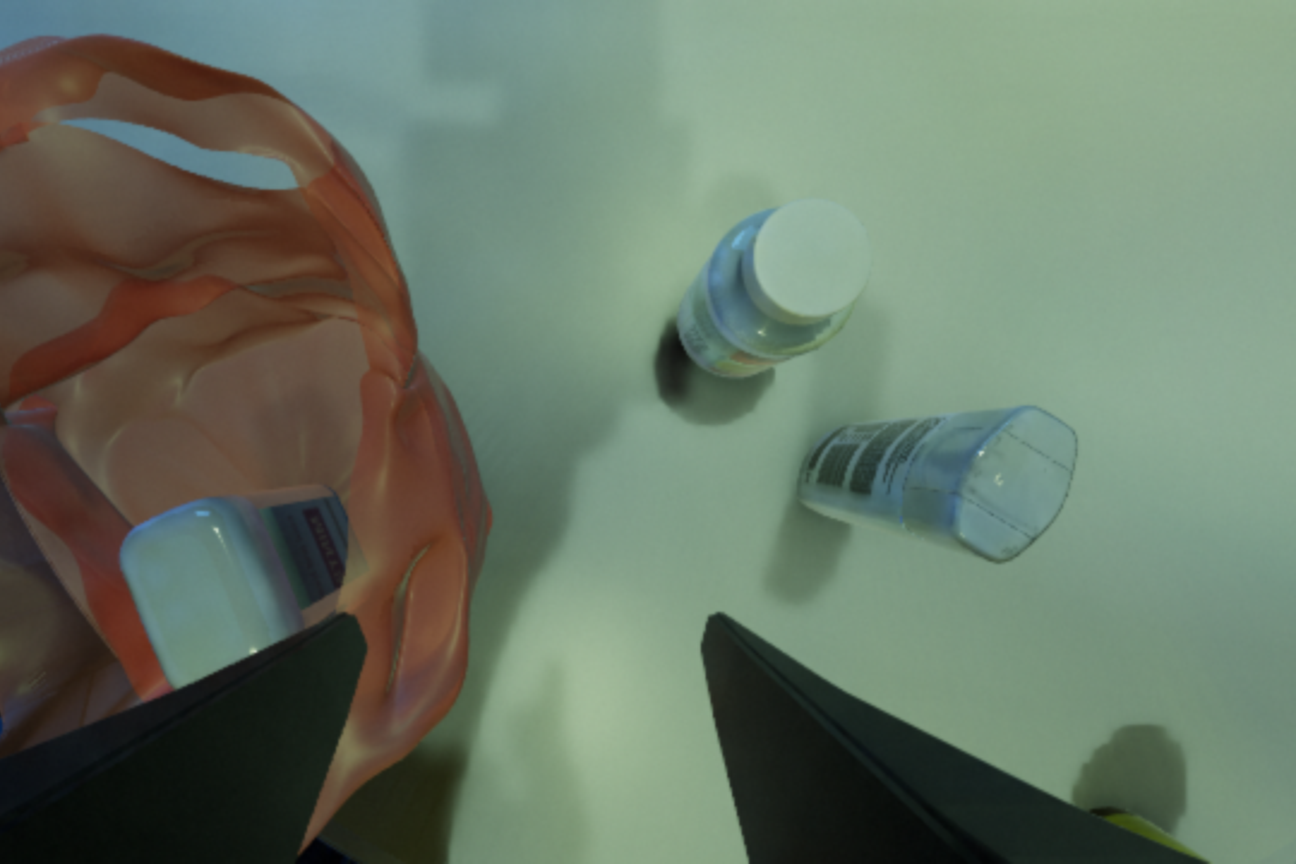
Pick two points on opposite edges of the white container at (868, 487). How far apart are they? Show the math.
Actual span ~ 4.4 cm
Edges: (861, 525), (882, 420)
Span in the image = sqrt((882 - 861)**2 + (525 - 420)**2) = 107 px
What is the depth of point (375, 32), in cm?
28.9
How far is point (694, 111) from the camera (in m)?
0.287
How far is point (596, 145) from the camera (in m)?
0.287
